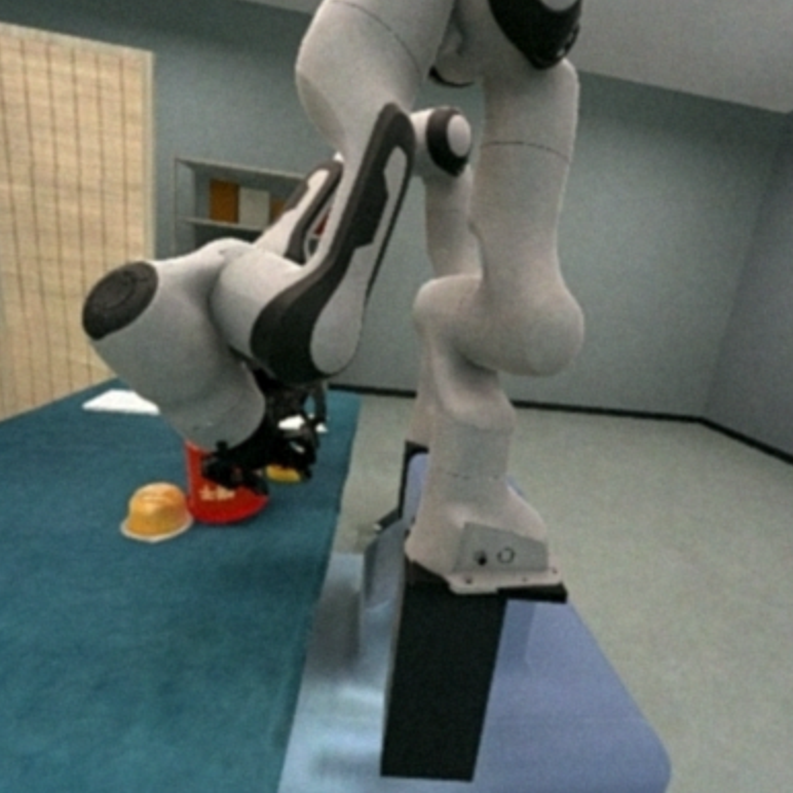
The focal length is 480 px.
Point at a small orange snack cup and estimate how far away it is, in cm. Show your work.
Pixel: (155, 522)
Endpoints: (121, 522), (184, 504)
Apparent size = √((184 - 121)² + (522 - 504)²) = 66 px
Real size ≈ 9.7 cm
Distance = focal length · real size / apparent size = 480 · 9.7 / 66 = 70.5 cm
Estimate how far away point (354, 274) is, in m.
0.405
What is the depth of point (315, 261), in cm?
39.4
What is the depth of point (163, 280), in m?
0.368
